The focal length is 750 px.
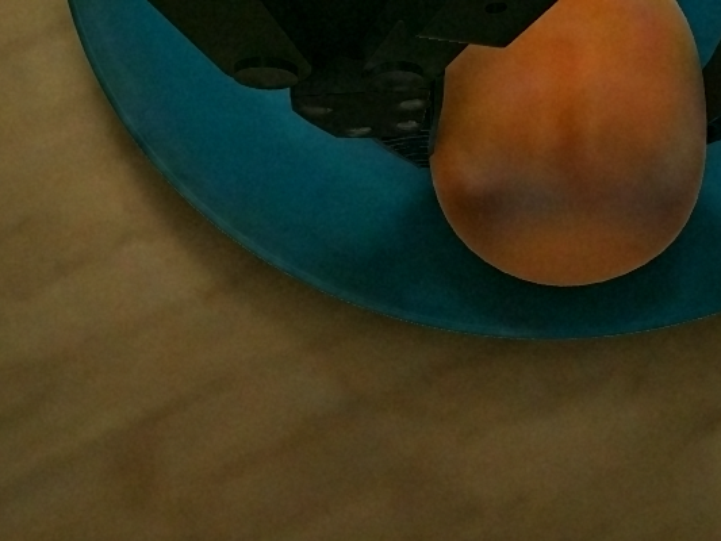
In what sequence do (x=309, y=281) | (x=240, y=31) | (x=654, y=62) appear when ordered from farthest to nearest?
(x=309, y=281), (x=654, y=62), (x=240, y=31)

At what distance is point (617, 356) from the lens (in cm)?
19.4

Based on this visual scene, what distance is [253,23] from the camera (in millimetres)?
97

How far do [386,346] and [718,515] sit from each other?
93 millimetres

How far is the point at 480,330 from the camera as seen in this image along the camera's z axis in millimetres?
176

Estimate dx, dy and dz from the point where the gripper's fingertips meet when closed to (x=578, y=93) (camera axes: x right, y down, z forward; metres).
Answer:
(-0.005, -0.002, -0.041)

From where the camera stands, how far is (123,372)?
20.3 centimetres

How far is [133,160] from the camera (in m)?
0.212

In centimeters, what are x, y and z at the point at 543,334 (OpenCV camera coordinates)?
(4.2, 1.5, 17.5)

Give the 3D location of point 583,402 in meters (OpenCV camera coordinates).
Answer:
(0.057, 0.034, 0.193)

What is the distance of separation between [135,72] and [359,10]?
0.107m

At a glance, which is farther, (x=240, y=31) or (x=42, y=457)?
(x=42, y=457)

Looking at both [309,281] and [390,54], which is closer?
[390,54]

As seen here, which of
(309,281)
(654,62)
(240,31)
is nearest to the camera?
(240,31)

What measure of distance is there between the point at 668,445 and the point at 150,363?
0.136 m

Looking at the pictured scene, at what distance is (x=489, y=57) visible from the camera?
15.3cm

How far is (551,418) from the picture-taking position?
0.634 ft

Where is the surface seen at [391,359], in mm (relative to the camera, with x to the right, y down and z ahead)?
(8, 23, 198)

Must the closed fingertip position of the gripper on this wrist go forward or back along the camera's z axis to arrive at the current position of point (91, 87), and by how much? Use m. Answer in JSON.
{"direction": "forward", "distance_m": 0.030}

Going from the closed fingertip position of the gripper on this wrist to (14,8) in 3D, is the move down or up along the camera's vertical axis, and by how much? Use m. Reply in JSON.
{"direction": "up", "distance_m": 0.045}

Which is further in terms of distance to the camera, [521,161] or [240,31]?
[521,161]

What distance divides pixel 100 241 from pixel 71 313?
2.1cm

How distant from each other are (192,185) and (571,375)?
0.354ft

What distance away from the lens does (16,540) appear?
0.650 ft

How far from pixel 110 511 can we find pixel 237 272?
71 millimetres

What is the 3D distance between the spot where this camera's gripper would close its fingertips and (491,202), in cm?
4.1

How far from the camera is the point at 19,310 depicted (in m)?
0.207
